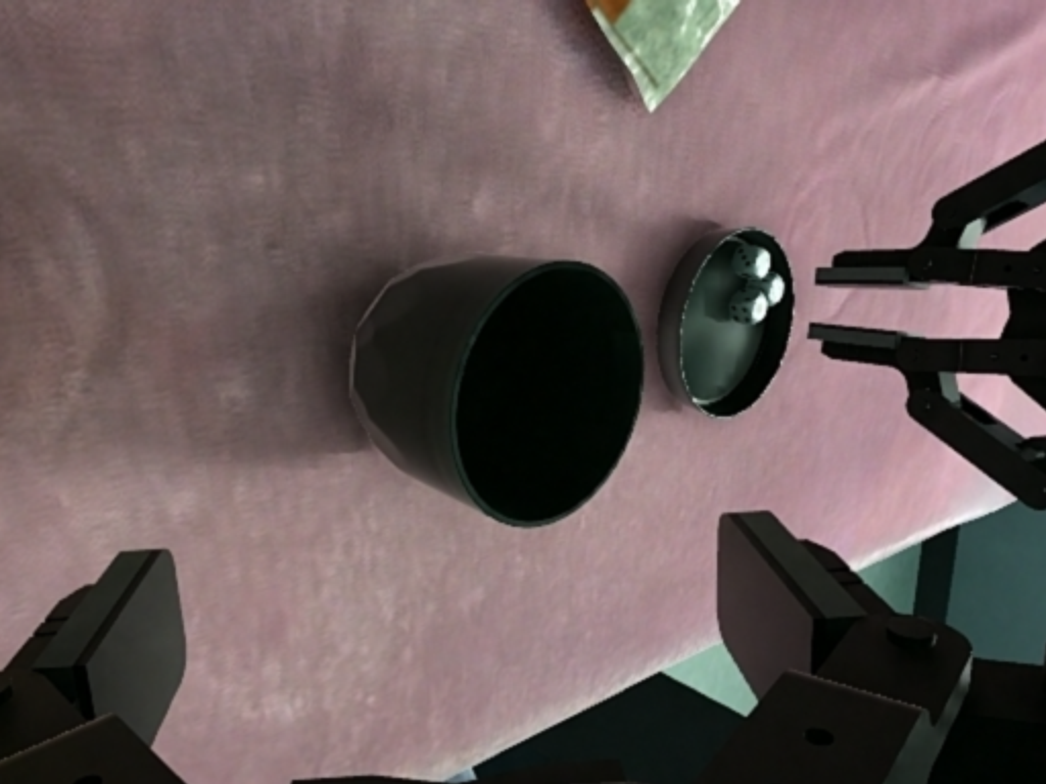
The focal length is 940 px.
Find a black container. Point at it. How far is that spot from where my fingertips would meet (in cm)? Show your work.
Where the fingertips would meet: at (448, 570), depth ≈ 15.4 cm
Black container: at (452, 348), depth ≈ 24.0 cm
Ahead = object depth - fingertip depth = 24.0 - 15.4 = 8.6 cm
Right of the fingertips ≈ 0.1 cm
Down from the fingertips ≈ -4.2 cm
Distance = sqrt(ahead^2 + right^2 + down^2) = sqrt(8.6^2 + 0.1^2 + (-4.2)^2) = 9.6 cm
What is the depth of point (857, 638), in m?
0.104
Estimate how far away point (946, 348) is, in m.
0.335
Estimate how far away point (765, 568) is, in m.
0.126
